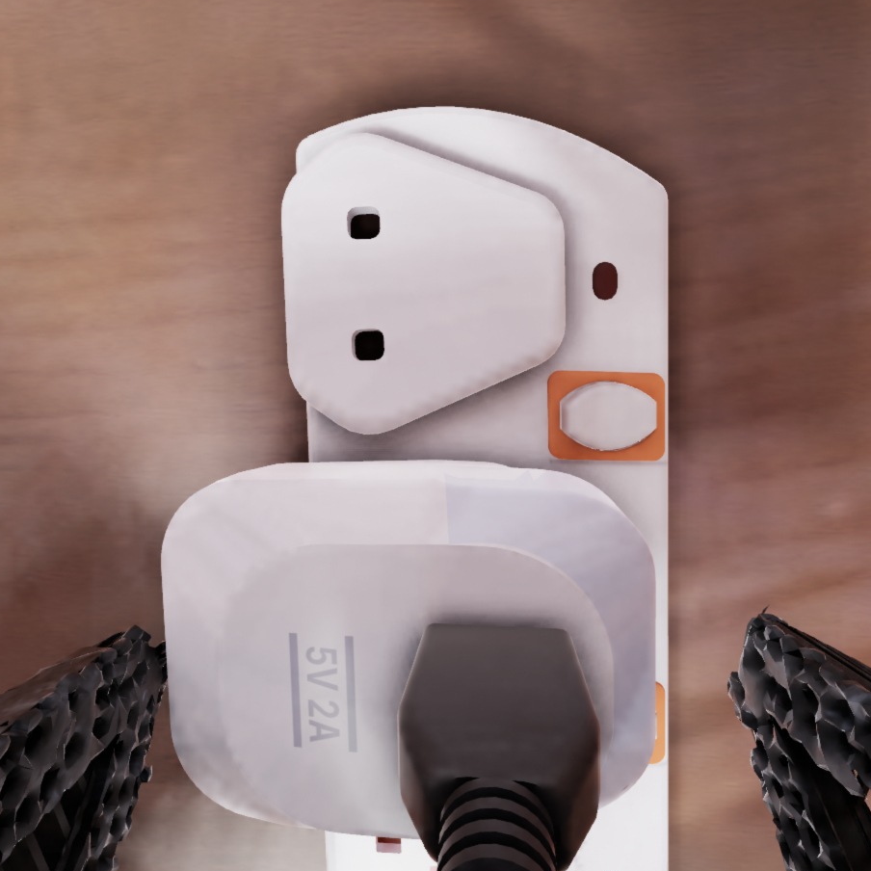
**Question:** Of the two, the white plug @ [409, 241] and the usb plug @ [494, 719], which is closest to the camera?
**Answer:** the usb plug

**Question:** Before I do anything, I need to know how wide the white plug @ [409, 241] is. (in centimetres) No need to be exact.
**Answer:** 4 cm

